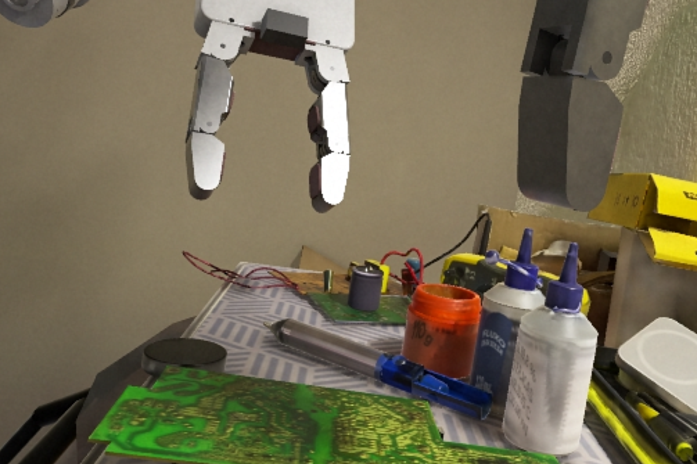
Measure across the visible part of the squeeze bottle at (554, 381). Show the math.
Real span ≈ 5.0 cm
Opposite edges: (511, 374), (588, 387)
Span in pixels = √((588 - 511)² + (387 - 374)²) = 78 px
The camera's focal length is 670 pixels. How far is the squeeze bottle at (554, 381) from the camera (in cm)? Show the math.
Depth = focal length × real span / span in pixels = 670 × 5.0 / 78 = 42.9 cm
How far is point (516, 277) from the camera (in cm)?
49.6
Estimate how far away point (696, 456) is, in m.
0.459
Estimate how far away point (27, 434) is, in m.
0.974
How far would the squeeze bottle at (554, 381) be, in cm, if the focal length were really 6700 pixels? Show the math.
Depth = focal length × real span / span in pixels = 6700 × 5.0 / 78 = 429.5 cm
